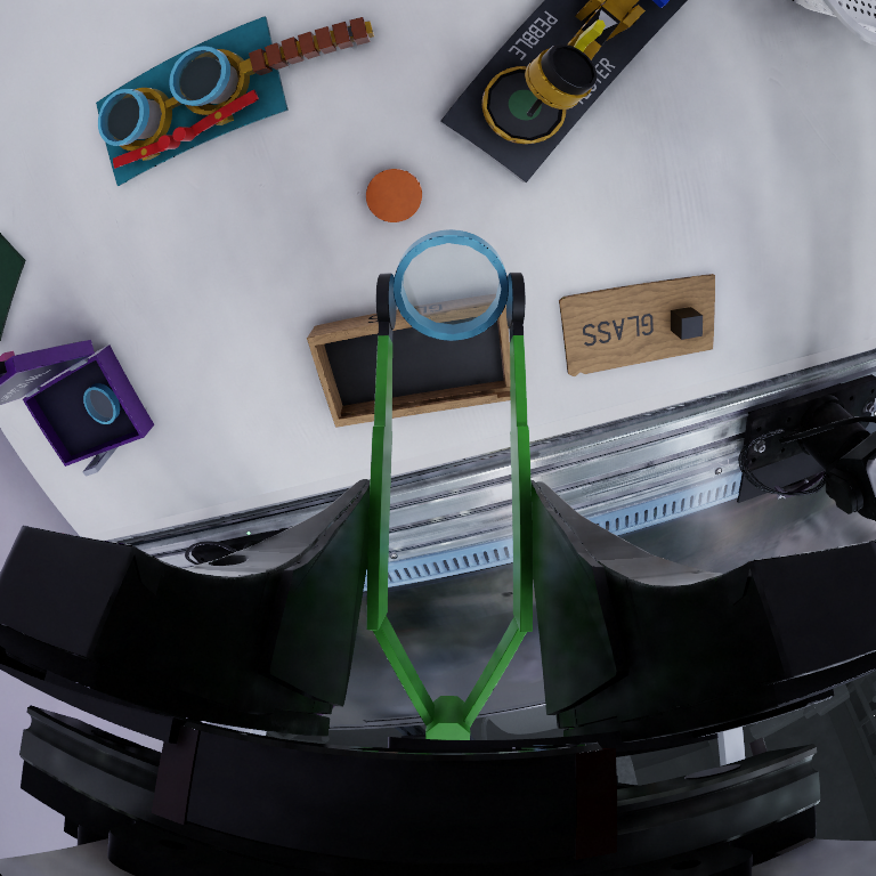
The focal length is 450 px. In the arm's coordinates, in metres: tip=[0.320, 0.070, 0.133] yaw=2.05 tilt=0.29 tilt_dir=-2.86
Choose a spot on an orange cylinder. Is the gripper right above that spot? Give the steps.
Orange cylinder: at (392, 199)
Spot straight below the gripper: (437, 291)
Gap right in the picture ≈ -0.027 m
Gap up in the picture ≈ 0.069 m
Picture right, in the arm's axes = (cos(yaw), sin(yaw)) = (cos(2.05), sin(2.05)) = (-0.461, 0.887)
Picture up, in the arm's axes = (-sin(yaw), cos(yaw)) = (-0.887, -0.461)
Move = gap right × picture right + gap up × picture up = -0.027 × (-0.461, 0.887) + 0.069 × (-0.887, -0.461) = (-0.049, -0.056) m
New position = tip + move = (0.320, 0.070) + (-0.049, -0.056) = (0.271, 0.014) m
Distance to move = √((-0.049)² + (-0.056)²) = 0.074 m
Lined up (within 0.02 m)? 0.074 ≥ 0.02, so no
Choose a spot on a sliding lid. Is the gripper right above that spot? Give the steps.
Sliding lid: at (662, 332)
Spot straight below the gripper: (437, 291)
Gap right in the picture ≈ 0.179 m
Gap up in the picture ≈ -0.028 m
Picture right, in the arm's axes = (cos(yaw), sin(yaw)) = (cos(2.05), sin(2.05)) = (-0.461, 0.887)
Picture up, in the arm's axes = (-sin(yaw), cos(yaw)) = (-0.887, -0.461)
Move = gap right × picture right + gap up × picture up = 0.179 × (-0.461, 0.887) + (-0.028) × (-0.887, -0.461) = (-0.058, 0.172) m
New position = tip + move = (0.320, 0.070) + (-0.058, 0.172) = (0.262, 0.242) m
Distance to move = √((-0.058)² + 0.172²) = 0.182 m
Lined up (within 0.02 m)? 0.182 ≥ 0.02, so no
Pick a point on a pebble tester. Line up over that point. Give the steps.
Pebble tester: at (511, 94)
Spot straight below the gripper: (437, 291)
Gap right in the picture ≈ 0.046 m
Gap up in the picture ≈ 0.137 m
Picture right, in the arm's axes = (cos(yaw), sin(yaw)) = (cos(2.05), sin(2.05)) = (-0.461, 0.887)
Picture up, in the arm's axes = (-sin(yaw), cos(yaw)) = (-0.887, -0.461)
Move = gap right × picture right + gap up × picture up = 0.046 × (-0.461, 0.887) + 0.137 × (-0.887, -0.461) = (-0.143, -0.022) m
New position = tip + move = (0.320, 0.070) + (-0.143, -0.022) = (0.177, 0.048) m
Distance to move = √((-0.143)² + (-0.022)²) = 0.145 m
Lined up before moving (within 0.02 m)? 0.145 ≥ 0.02, so no
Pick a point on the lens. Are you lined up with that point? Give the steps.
Lens: at (451, 269)
Spot straight below the gripper: (437, 291)
Gap right in the picture ≈ 0.003 m
Gap up in the picture ≈ 0.054 m
Picture right, in the arm's axes = (cos(yaw), sin(yaw)) = (cos(2.05), sin(2.05)) = (-0.461, 0.887)
Picture up, in the arm's axes = (-sin(yaw), cos(yaw)) = (-0.887, -0.461)
Move = gap right × picture right + gap up × picture up = 0.003 × (-0.461, 0.887) + 0.054 × (-0.887, -0.461) = (-0.049, -0.022) m
New position = tip + move = (0.320, 0.070) + (-0.049, -0.022) = (0.271, 0.048) m
Distance to move = √((-0.049)² + (-0.022)²) = 0.054 m
Lined up (within 0.02 m)? 0.054 ≥ 0.02, so no
